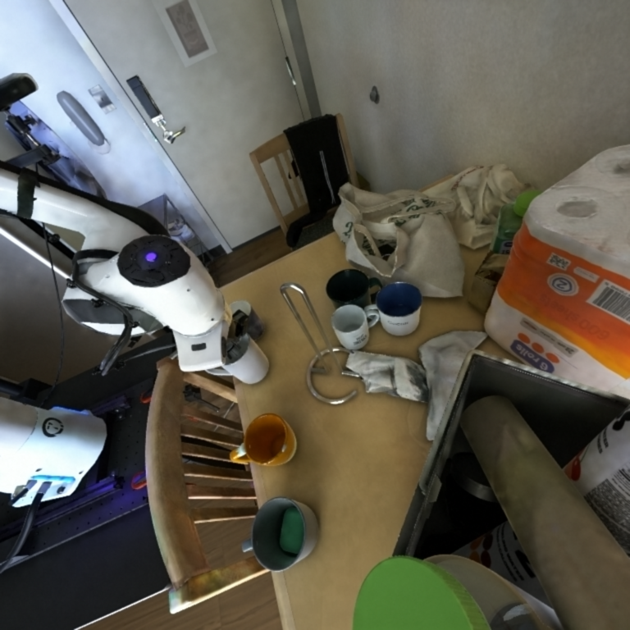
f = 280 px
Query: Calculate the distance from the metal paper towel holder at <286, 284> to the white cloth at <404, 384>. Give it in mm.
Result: Roughly 314 mm in a straight line.
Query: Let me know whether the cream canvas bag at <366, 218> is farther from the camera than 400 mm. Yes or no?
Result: Yes.
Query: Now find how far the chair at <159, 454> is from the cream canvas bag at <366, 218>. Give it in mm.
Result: They're about 770 mm apart.
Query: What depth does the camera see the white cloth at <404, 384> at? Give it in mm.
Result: That's 544 mm.
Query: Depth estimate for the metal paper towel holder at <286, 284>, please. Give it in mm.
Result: 401 mm, roughly.
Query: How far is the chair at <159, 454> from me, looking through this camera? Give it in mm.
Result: 540 mm from the camera.
